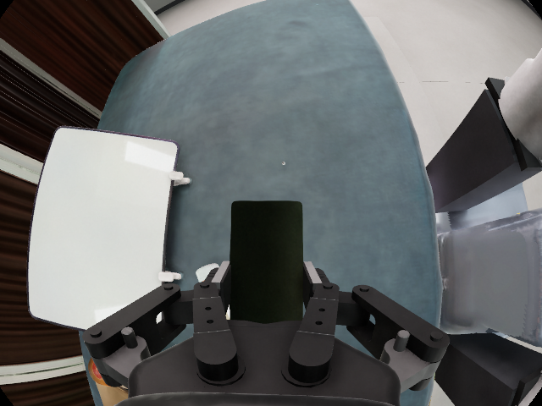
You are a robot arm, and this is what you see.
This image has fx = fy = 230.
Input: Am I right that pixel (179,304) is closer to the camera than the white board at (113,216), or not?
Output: yes
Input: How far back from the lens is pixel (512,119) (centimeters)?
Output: Depth: 18.1 cm.
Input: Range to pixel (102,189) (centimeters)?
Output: 25.8 cm.
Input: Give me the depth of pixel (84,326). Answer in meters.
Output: Around 0.204 m.
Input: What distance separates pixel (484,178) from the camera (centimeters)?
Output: Approximately 28.3 cm.
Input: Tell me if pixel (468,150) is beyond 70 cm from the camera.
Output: no
